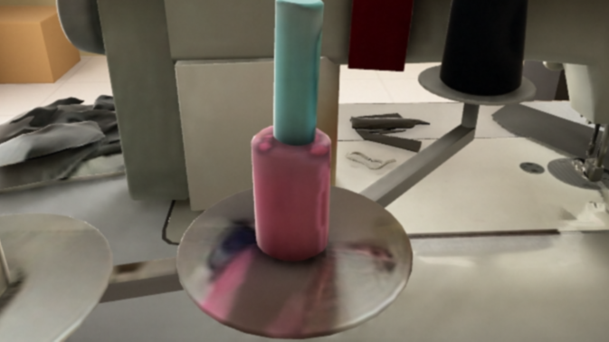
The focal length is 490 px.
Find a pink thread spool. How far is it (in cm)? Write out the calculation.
Position in the image: (296, 206)
Edge pixels: (253, 193), (329, 193)
Size in pixels = 329 - 253 = 76 px
Actual size ≈ 3.6 cm
Distance from the camera = focal length * actual size / size in pixels = 490 * 3.6 / 76 = 23.2 cm
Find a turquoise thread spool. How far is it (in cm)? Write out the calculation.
Position in the image: (294, 109)
Edge pixels: (274, 69), (319, 70)
Size in pixels = sqrt((319 - 274)^2 + (70 - 69)^2) = 45 px
Actual size ≈ 1.9 cm
Distance from the camera = focal length * actual size / size in pixels = 490 * 1.9 / 45 = 20.7 cm
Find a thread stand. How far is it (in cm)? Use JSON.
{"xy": [227, 251], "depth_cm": 24.9}
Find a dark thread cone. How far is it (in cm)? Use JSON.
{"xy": [499, 0], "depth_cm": 32.5}
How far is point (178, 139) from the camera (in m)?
0.440
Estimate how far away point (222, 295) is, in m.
0.222
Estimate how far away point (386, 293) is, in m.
0.224
